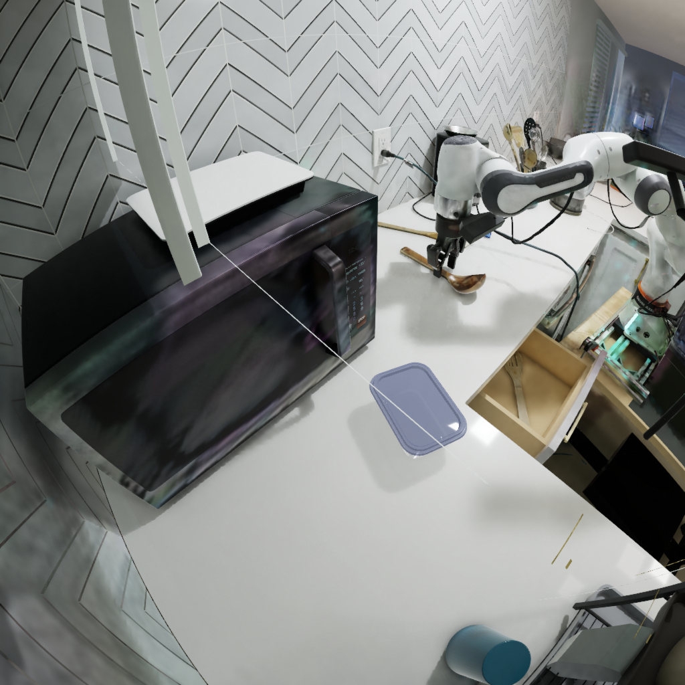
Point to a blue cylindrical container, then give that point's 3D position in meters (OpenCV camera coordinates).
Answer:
(490, 659), at (0.156, 0.334, 0.232)

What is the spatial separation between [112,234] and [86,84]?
12.03 inches

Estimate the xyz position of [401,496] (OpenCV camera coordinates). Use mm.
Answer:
(92, 242, 502)

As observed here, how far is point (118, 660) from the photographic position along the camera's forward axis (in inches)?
7.92

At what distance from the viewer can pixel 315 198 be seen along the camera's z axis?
0.48 metres

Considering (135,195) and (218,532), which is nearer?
(218,532)

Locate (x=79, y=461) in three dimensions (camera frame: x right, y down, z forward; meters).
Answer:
(-0.477, 0.215, 0.475)

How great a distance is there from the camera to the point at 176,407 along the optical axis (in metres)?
0.40

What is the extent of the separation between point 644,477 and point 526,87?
195.1cm

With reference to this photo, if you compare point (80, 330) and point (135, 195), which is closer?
point (80, 330)

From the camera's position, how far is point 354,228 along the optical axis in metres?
0.48

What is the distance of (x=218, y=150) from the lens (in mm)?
646

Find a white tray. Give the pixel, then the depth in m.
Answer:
(277, 178), 0.470 m

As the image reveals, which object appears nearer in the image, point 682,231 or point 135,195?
point 135,195

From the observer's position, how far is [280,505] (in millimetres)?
500

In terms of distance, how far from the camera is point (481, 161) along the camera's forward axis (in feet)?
2.02

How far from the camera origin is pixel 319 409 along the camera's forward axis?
0.62m

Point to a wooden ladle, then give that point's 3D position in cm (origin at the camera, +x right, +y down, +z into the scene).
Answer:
(470,285), at (32.4, -14.3, 82.8)

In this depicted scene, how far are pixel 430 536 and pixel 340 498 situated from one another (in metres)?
0.15

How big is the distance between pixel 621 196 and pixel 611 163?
1404mm
